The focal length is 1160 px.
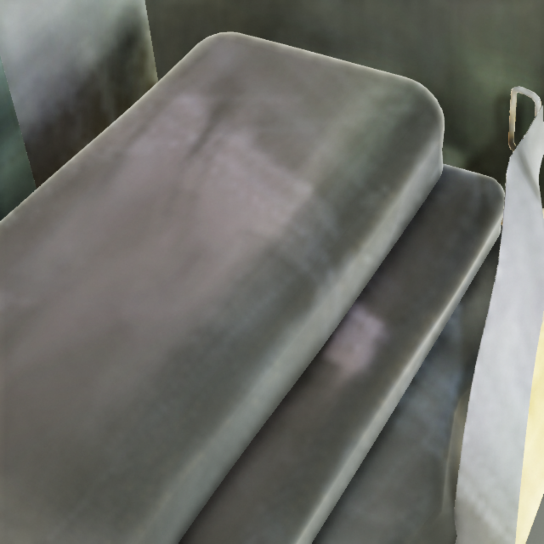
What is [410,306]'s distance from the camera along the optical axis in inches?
28.53

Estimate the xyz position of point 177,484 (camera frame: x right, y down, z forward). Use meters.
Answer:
(-0.048, 0.108, 0.590)

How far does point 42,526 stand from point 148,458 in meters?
0.063

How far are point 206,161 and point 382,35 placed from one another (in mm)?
207

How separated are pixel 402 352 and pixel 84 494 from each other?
0.238 meters

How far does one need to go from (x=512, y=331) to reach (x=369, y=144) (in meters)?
0.149

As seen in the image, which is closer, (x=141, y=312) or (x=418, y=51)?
(x=141, y=312)

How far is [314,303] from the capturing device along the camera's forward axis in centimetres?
67.1

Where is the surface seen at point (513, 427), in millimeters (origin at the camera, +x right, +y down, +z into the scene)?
(148, 95, 708)

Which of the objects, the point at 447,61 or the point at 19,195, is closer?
the point at 19,195

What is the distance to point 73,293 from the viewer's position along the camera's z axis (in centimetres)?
64.9

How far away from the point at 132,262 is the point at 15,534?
186 mm

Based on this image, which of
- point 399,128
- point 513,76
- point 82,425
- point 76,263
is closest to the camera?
point 82,425

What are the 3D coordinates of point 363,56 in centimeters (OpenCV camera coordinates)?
(7.0, -16.4, 88.0)

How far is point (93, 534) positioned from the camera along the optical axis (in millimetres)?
544

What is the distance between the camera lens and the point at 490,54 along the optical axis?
0.819 meters

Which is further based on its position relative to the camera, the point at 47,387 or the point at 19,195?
the point at 19,195

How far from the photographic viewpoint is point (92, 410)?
0.585m

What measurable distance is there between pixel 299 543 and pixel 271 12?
442mm

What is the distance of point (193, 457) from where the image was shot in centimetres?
59.8

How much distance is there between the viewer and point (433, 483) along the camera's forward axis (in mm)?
680

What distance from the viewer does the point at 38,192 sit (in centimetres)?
72.2

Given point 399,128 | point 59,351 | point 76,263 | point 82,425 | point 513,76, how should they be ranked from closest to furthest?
1. point 82,425
2. point 59,351
3. point 76,263
4. point 399,128
5. point 513,76
